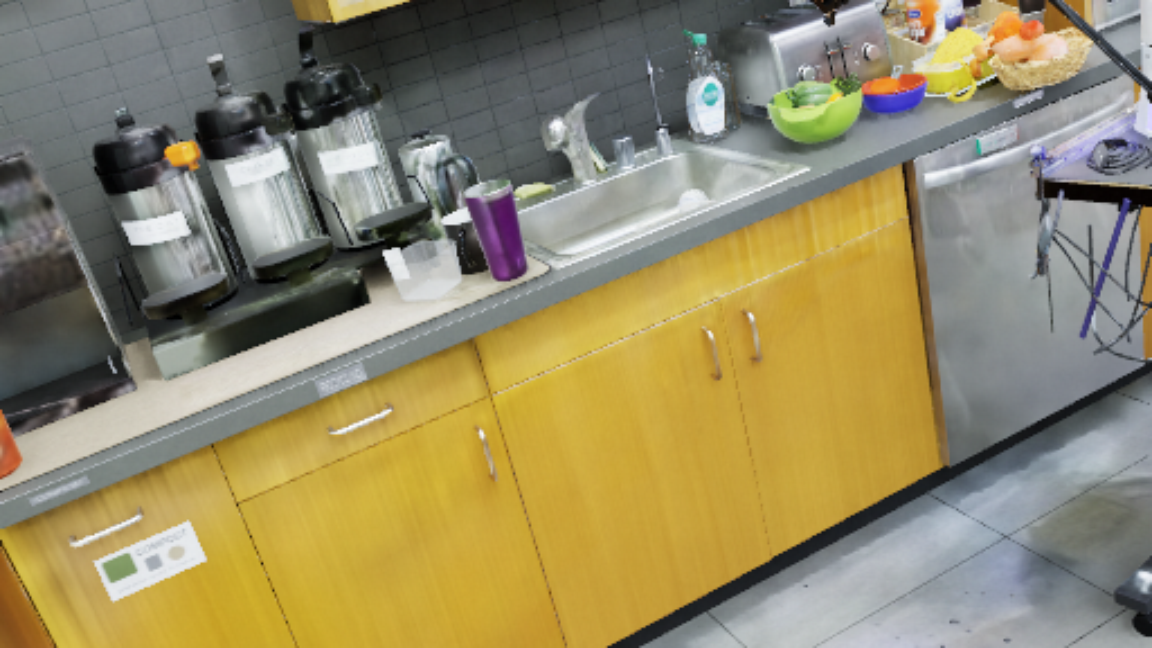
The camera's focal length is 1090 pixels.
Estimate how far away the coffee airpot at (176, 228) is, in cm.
187.9
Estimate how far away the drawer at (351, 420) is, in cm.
172.0
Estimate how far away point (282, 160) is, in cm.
191.9
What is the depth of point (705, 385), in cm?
202.9
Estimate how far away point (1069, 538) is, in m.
2.223
